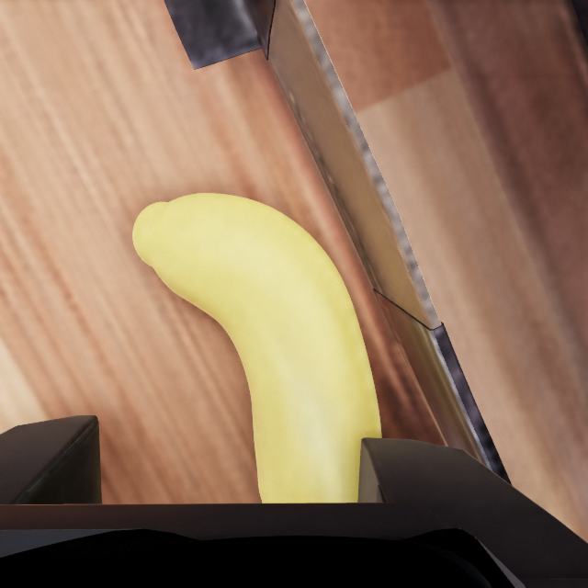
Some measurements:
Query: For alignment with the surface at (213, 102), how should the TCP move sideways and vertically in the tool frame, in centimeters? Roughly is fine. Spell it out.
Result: one centimetre left / six centimetres up
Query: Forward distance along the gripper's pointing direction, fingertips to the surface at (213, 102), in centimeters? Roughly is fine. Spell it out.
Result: two centimetres
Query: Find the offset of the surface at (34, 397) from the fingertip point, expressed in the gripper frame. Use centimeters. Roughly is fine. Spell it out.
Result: three centimetres left / one centimetre up / two centimetres forward
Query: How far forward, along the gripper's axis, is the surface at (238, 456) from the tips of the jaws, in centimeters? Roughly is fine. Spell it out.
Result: two centimetres
